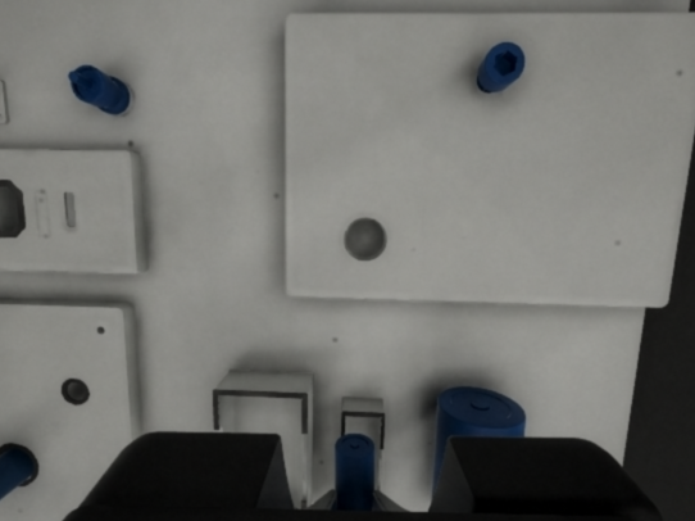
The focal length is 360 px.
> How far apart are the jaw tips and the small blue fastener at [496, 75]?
Around 16.1cm
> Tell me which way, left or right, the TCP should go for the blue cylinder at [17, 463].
Left
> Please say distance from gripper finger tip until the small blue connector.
Around 18.7cm
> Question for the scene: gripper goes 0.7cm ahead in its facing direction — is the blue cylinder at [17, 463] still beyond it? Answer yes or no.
Yes
